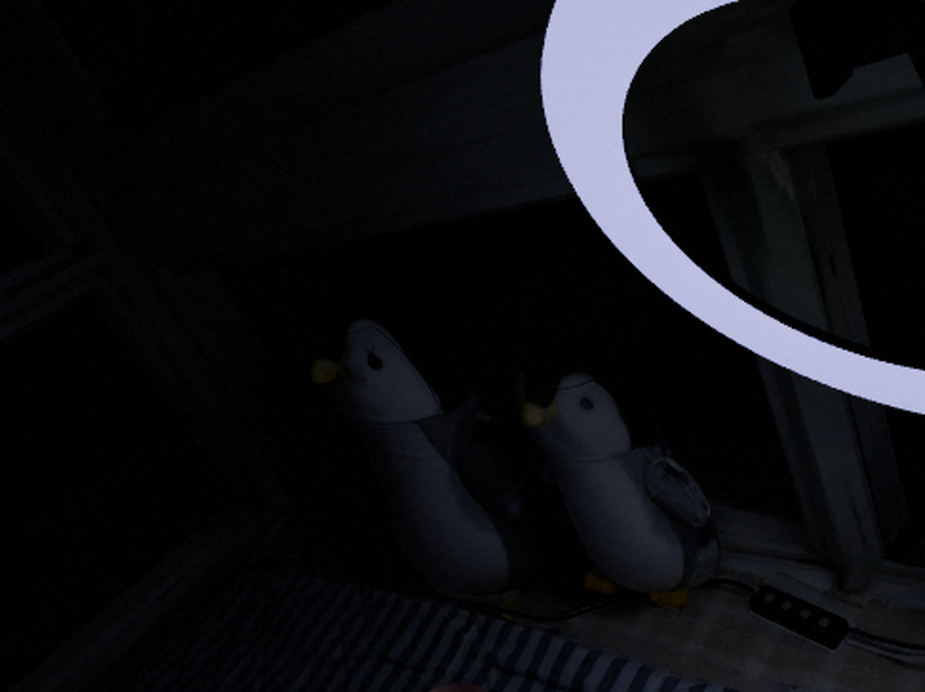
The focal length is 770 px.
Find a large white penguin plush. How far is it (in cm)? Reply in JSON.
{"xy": [455, 493], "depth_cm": 63.4}
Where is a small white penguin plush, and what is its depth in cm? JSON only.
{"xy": [613, 485], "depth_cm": 55.3}
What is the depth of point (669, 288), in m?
0.371
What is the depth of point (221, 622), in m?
0.791
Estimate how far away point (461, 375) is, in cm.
61.2
